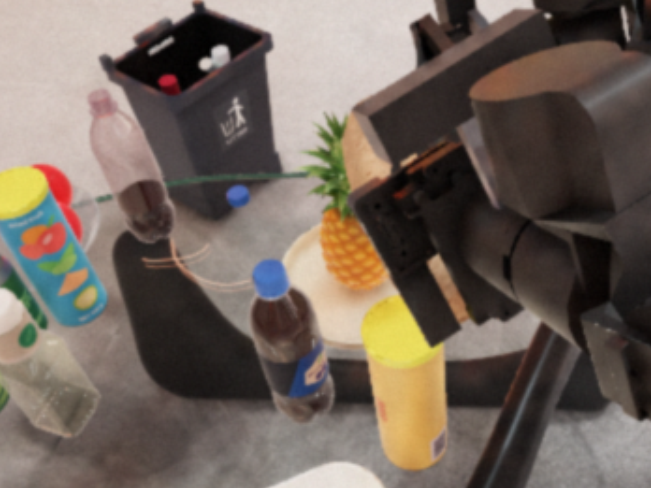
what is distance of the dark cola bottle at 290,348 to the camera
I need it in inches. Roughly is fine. 29in
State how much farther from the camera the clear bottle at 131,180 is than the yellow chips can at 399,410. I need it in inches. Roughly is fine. 10in
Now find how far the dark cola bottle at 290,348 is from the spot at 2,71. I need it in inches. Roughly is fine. 66in
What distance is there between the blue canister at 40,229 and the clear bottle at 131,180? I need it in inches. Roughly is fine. 5in
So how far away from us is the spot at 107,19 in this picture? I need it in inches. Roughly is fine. 87in
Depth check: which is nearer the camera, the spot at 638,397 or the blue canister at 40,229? the spot at 638,397
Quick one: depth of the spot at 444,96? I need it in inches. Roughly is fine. 13in
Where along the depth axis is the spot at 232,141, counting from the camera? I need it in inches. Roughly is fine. 60in
